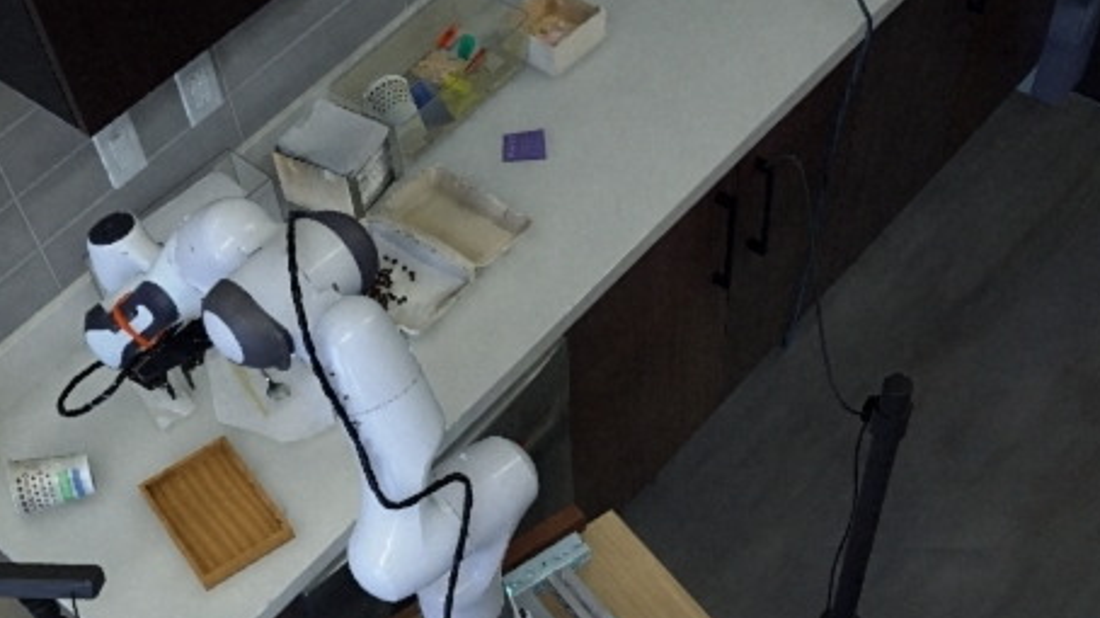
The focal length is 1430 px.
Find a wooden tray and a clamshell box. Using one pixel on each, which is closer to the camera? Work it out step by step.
Wooden tray: pixel (238, 522), depth ~ 208.7 cm
Clamshell box: pixel (442, 233), depth ~ 234.5 cm
Depths: 208.7 < 234.5
Closer to the camera: wooden tray
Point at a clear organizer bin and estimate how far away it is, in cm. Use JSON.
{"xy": [490, 71], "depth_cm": 246.1}
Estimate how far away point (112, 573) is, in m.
2.077
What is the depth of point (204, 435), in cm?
219.3
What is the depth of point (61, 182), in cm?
213.2
